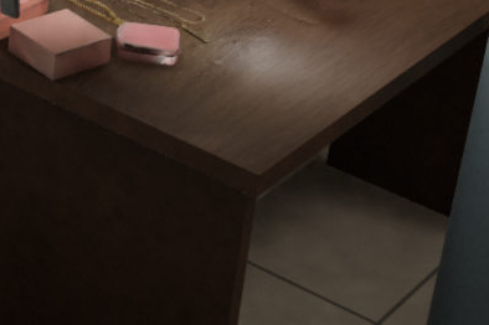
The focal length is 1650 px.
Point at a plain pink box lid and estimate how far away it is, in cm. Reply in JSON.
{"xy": [49, 36], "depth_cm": 163.9}
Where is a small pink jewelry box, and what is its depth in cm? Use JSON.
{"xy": [161, 47], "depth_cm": 165.1}
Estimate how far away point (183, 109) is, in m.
1.585
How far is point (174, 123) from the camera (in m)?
1.561
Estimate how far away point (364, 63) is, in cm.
169.0
